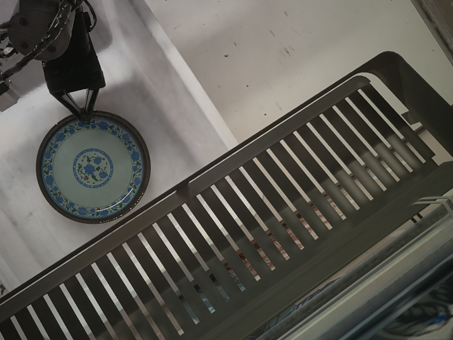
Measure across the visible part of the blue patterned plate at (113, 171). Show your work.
Actual size: about 15.2 cm
Edges: (36, 178), (150, 156)
Apparent size = sqrt((150 - 36)^2 + (178 - 156)^2) = 116 px
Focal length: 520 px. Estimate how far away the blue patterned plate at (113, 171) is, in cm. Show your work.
Depth = focal length * actual size / apparent size = 520 * 15.2 / 116 = 68.1 cm
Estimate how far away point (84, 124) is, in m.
0.704
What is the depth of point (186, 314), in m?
0.395
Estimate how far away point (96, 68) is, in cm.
60.2
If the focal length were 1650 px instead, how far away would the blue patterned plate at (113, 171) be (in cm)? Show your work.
Depth = focal length * actual size / apparent size = 1650 * 15.2 / 116 = 216.2 cm
